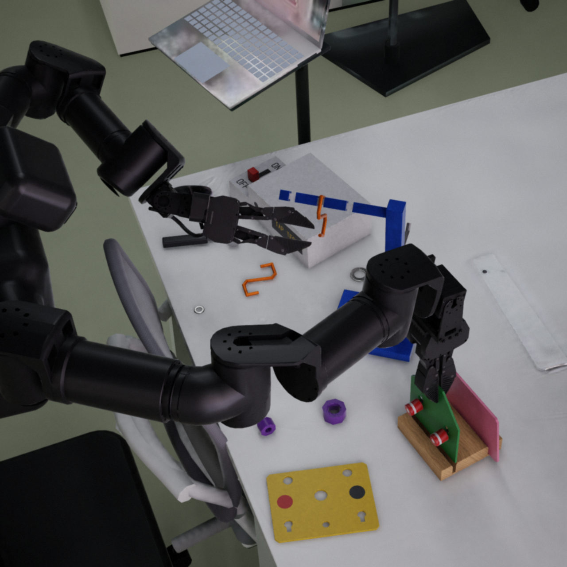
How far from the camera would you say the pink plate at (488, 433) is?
2.00 meters

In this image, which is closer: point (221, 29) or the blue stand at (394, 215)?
the blue stand at (394, 215)

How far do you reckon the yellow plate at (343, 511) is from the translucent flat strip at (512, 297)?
0.57 meters

